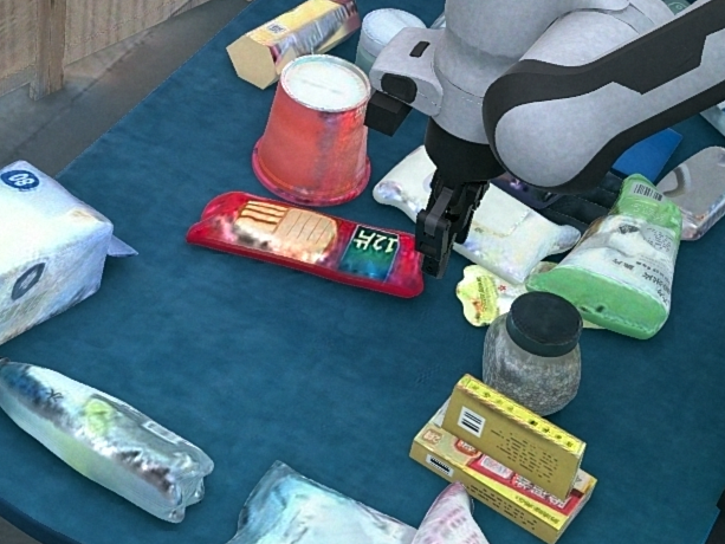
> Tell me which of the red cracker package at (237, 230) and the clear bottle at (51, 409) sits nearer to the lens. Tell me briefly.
The closer one is the clear bottle.
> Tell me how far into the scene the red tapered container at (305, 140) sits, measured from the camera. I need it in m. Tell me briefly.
I'd say 1.61 m.
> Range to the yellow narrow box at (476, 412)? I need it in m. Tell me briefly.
1.40 m, roughly.
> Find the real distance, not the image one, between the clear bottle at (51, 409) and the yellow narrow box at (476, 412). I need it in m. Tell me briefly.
Around 0.35 m.
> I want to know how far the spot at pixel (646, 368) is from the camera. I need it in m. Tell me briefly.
That's 1.56 m.
